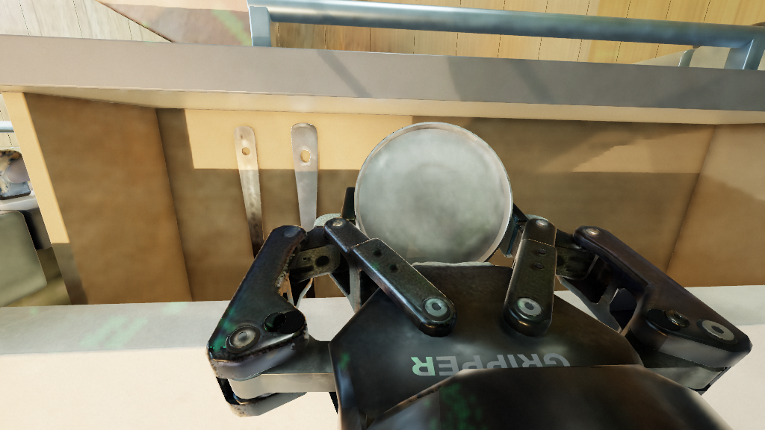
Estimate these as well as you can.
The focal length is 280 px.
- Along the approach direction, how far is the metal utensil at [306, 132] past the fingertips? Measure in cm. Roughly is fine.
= 14
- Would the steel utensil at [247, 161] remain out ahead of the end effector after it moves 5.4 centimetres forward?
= Yes.
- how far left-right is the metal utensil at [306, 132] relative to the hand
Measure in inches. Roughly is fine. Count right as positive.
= -4
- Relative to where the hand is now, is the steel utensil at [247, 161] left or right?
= left
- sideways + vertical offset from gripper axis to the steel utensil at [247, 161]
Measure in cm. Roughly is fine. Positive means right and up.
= [-15, -2]
